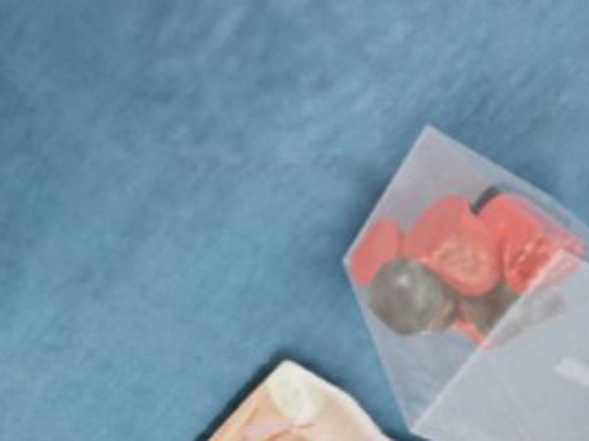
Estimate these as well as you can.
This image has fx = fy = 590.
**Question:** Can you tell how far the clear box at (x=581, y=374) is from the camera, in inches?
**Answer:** 8.2 inches.

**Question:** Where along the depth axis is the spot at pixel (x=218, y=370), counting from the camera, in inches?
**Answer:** 12.7 inches.

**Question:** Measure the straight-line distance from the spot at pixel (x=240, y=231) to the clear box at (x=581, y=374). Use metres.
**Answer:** 0.154 metres.

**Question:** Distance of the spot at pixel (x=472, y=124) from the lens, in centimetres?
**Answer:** 28.8 centimetres.

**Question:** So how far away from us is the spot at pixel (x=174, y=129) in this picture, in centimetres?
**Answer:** 26.2 centimetres.

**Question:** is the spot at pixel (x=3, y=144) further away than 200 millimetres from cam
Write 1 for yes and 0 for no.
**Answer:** 1

